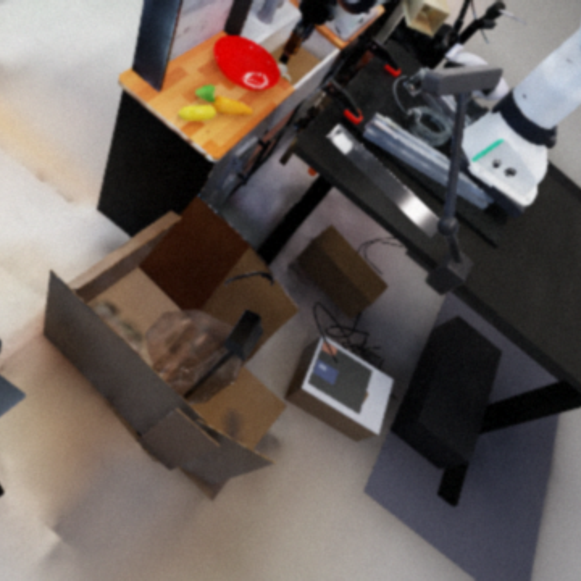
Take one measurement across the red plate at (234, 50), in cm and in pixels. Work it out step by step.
Physical size: about 18.0 cm
Edges: (220, 38), (270, 88)
Size in the image = sqrt((270 - 220)^2 + (88 - 38)^2) = 71 px
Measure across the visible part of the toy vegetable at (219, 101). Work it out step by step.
Physical size: about 12.4 cm
Edges: (197, 88), (244, 116)
Size in the image = sqrt((244 - 197)^2 + (116 - 88)^2) = 55 px
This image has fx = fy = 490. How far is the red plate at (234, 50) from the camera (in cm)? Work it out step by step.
Distance from the camera = focal length * physical size / size in the image = 490 * 18.0 / 71 = 124.2 cm
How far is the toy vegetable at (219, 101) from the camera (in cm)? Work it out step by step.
Distance from the camera = focal length * physical size / size in the image = 490 * 12.4 / 55 = 110.5 cm
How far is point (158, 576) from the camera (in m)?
1.19
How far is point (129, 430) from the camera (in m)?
1.30
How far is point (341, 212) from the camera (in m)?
2.01
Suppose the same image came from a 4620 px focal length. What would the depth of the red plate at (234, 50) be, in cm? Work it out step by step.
Distance from the camera = focal length * physical size / size in the image = 4620 * 18.0 / 71 = 1171.3 cm
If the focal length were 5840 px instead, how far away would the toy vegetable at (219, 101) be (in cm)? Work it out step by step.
Distance from the camera = focal length * physical size / size in the image = 5840 * 12.4 / 55 = 1316.7 cm
